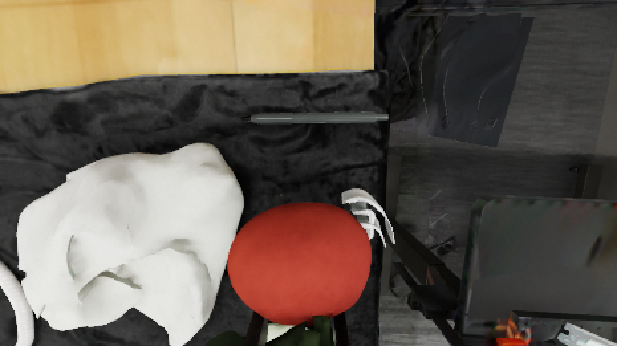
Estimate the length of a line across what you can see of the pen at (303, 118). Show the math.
Actual size ≈ 14.4 cm
Edge pixels: (240, 118), (388, 118)
Size in pixels = 388 − 240 = 148 px
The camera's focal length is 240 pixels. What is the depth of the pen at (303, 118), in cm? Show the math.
Depth = focal length × actual size / size in pixels = 240 × 14.4 / 148 = 23.4 cm
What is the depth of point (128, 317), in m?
0.271
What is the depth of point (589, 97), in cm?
111.9
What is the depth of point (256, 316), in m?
0.134
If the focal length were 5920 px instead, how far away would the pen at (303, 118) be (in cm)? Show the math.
Depth = focal length × actual size / size in pixels = 5920 × 14.4 / 148 = 576.0 cm
